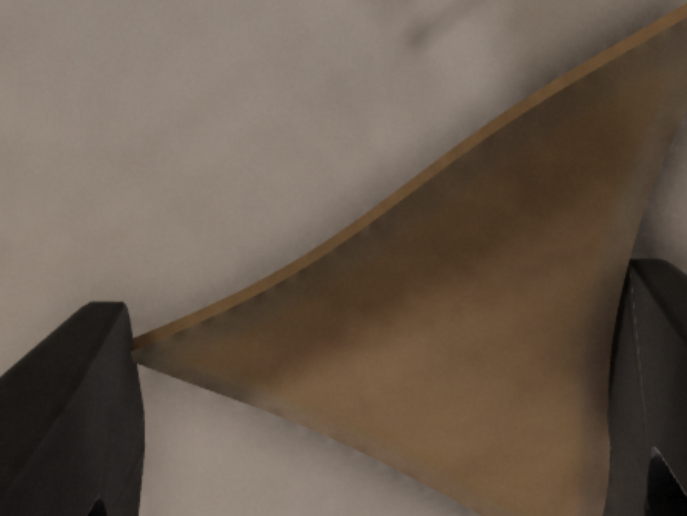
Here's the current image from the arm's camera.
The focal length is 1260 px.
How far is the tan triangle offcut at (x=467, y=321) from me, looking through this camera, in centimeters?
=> About 9.3 centimeters
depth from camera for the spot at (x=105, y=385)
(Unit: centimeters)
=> About 8.6 centimeters
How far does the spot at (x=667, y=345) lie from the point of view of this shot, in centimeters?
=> About 7.9 centimeters
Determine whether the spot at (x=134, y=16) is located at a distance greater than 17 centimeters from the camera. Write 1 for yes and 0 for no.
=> 0
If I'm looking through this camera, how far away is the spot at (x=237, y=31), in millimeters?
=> About 115 millimeters
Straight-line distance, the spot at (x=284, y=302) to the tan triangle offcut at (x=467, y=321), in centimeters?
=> About 1.4 centimeters
